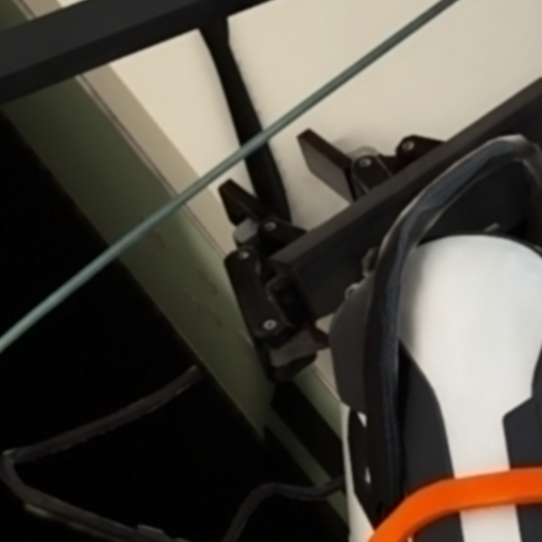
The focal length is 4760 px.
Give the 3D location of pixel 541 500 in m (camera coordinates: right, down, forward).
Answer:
(0.090, 0.077, 1.590)

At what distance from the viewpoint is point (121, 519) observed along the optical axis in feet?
7.94

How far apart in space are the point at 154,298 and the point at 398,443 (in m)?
0.55

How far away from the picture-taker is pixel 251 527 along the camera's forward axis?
222.6 centimetres

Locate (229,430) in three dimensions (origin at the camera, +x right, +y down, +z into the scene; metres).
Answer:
(-0.019, 0.073, 2.171)

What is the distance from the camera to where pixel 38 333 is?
7.751ft

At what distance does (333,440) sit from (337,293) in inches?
10.67

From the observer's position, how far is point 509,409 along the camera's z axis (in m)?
1.63

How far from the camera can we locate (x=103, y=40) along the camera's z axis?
168.4cm

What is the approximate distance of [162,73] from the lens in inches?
79.40

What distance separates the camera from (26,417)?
97.35 inches

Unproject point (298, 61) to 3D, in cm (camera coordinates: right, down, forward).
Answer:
(1.2, -8.9, 202.2)

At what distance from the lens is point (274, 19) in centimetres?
203.1

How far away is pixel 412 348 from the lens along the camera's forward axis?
1.65 m
